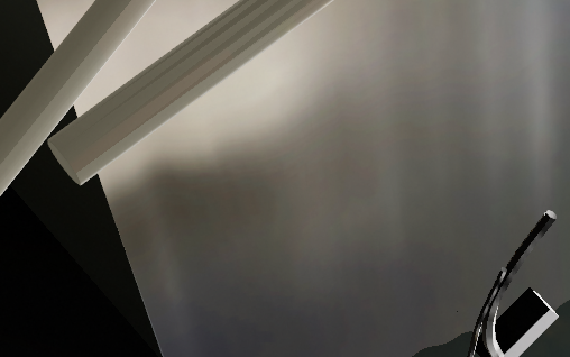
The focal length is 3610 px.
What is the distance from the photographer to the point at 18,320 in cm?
536.6

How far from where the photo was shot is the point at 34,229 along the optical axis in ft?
17.796

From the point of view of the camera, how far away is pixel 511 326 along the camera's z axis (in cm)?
452.5

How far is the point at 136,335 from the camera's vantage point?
5337 mm

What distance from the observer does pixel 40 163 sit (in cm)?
580.2
